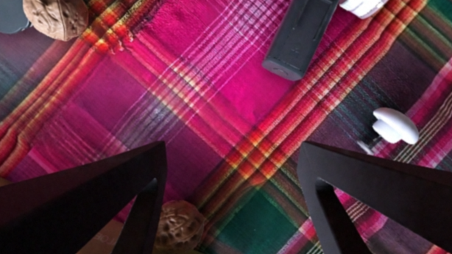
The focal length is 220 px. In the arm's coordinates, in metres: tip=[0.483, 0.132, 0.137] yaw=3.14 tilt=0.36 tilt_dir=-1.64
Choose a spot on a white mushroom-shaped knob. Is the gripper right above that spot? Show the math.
White mushroom-shaped knob: at (391, 132)
Where the gripper would land: (221, 134)
Error right in the image ~ 0.099 m
Error up in the image ~ 0.004 m
Image right, in the arm's axes = (cos(yaw), sin(yaw)) = (cos(3.14), sin(3.14)) = (-1.000, 0.002)
Image up, in the arm's axes = (-sin(yaw), cos(yaw)) = (-0.002, -1.000)
Move = error right * image right + error up * image up = 0.099 * (-1.000, 0.002) + 0.004 * (-0.002, -1.000) = (-0.099, -0.004) m
Goal = tip + move = (0.483, 0.132) + (-0.099, -0.004) = (0.384, 0.128) m
Length of the move = sqrt((-0.099)**2 + (-0.004)**2) = 0.099 m
Lined up (within 0.02 m)? 0.099 >= 0.02, so no
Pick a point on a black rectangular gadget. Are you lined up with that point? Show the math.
Black rectangular gadget: at (284, 51)
Where the gripper would land: (221, 134)
Error right in the image ~ 0.034 m
Error up in the image ~ 0.050 m
Image right, in the arm's axes = (cos(yaw), sin(yaw)) = (cos(3.14), sin(3.14)) = (-1.000, 0.002)
Image up, in the arm's axes = (-sin(yaw), cos(yaw)) = (-0.002, -1.000)
Move = error right * image right + error up * image up = 0.034 * (-1.000, 0.002) + 0.050 * (-0.002, -1.000) = (-0.034, -0.050) m
Goal = tip + move = (0.483, 0.132) + (-0.034, -0.050) = (0.449, 0.082) m
Length of the move = sqrt((-0.034)**2 + (-0.050)**2) = 0.060 m
Lined up (within 0.02 m)? 0.060 >= 0.02, so no
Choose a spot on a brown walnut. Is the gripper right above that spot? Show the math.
Brown walnut: at (62, 7)
Where the gripper would land: (221, 134)
Error right in the image ~ -0.085 m
Error up in the image ~ 0.071 m
Image right, in the arm's axes = (cos(yaw), sin(yaw)) = (cos(3.14), sin(3.14)) = (-1.000, 0.002)
Image up, in the arm's axes = (-sin(yaw), cos(yaw)) = (-0.002, -1.000)
Move = error right * image right + error up * image up = -0.085 * (-1.000, 0.002) + 0.071 * (-0.002, -1.000) = (0.085, -0.071) m
Goal = tip + move = (0.483, 0.132) + (0.085, -0.071) = (0.568, 0.061) m
Length of the move = sqrt(0.085**2 + (-0.071)**2) = 0.111 m
Lined up (within 0.02 m)? 0.111 >= 0.02, so no
